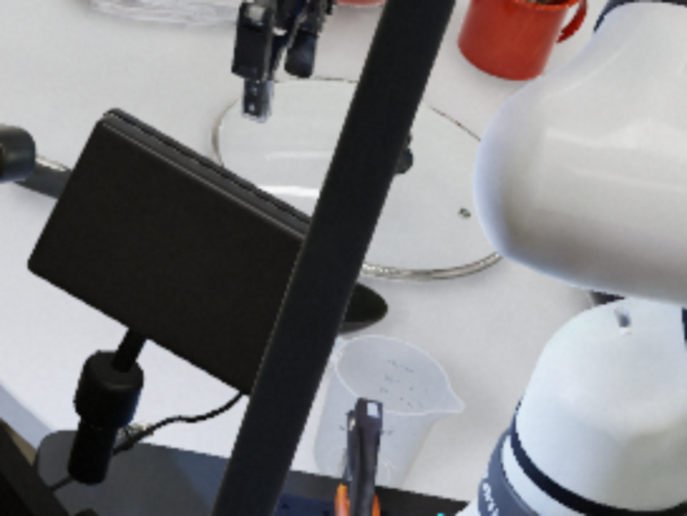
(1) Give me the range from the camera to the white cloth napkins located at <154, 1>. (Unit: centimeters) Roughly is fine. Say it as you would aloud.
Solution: two hundred eighty-two centimetres
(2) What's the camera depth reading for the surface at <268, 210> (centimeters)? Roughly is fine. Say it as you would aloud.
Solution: one hundred eighty-one centimetres
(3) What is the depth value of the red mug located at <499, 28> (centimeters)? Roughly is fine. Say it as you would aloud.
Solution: two hundred eighty-seven centimetres
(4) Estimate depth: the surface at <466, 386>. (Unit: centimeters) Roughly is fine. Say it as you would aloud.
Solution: two hundred fifty-six centimetres
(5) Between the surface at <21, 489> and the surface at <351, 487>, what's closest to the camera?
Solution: the surface at <21, 489>
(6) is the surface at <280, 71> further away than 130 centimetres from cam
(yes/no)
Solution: yes
